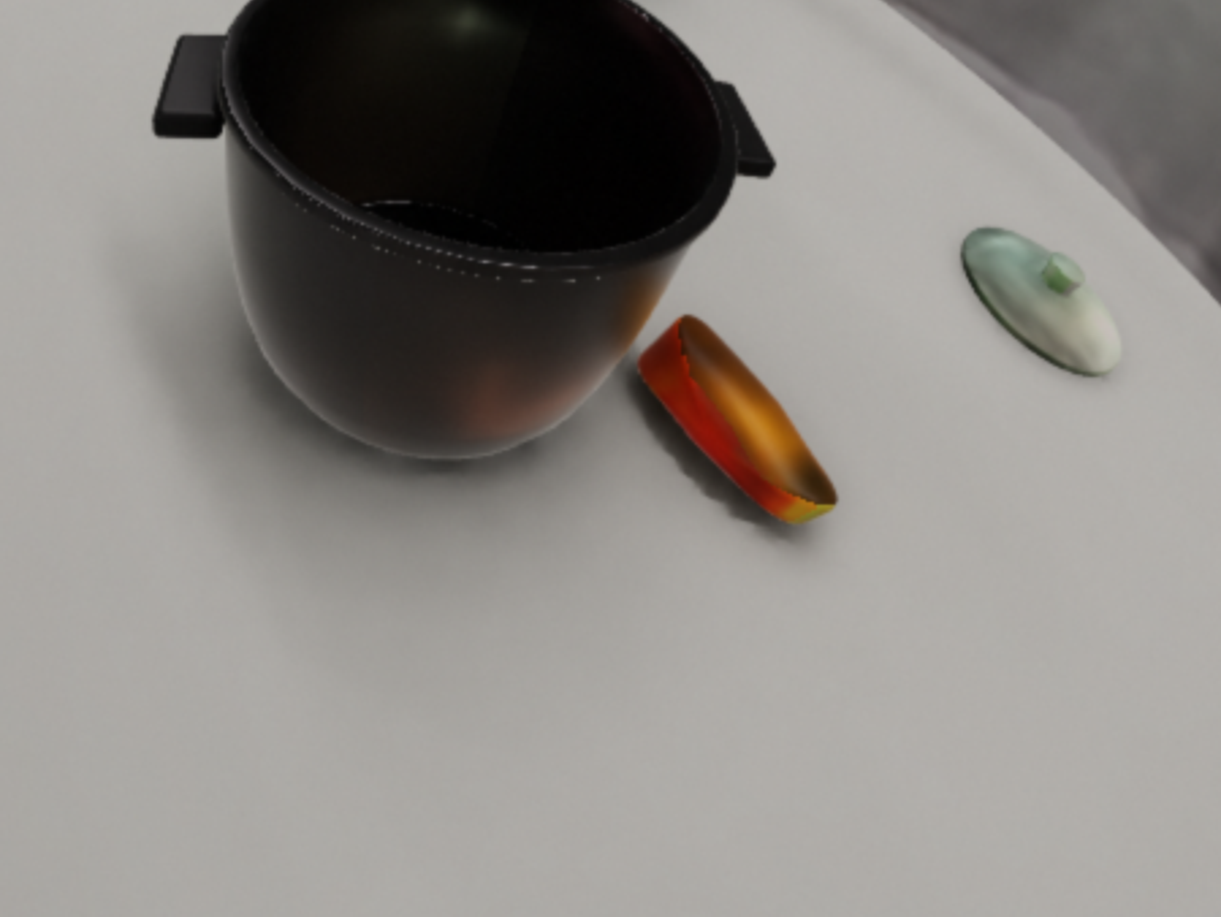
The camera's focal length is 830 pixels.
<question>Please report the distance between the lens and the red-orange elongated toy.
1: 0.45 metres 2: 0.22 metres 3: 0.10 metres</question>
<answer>2: 0.22 metres</answer>
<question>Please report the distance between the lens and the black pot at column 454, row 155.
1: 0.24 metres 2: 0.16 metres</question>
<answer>1: 0.24 metres</answer>
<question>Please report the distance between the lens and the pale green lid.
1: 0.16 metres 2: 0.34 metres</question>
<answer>2: 0.34 metres</answer>
